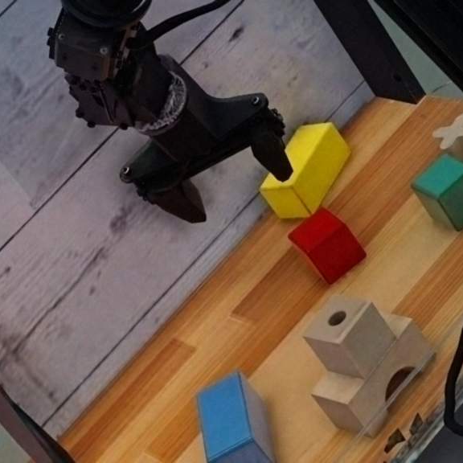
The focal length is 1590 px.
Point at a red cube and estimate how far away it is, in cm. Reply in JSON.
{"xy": [341, 253], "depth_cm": 94.4}
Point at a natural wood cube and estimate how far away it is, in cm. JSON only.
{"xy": [351, 341], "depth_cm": 81.3}
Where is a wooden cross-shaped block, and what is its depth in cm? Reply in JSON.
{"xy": [456, 141], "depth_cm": 93.6}
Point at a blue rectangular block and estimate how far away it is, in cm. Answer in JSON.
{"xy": [240, 431], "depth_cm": 85.2}
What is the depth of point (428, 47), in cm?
61.1
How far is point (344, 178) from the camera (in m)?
1.027
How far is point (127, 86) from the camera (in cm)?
88.6
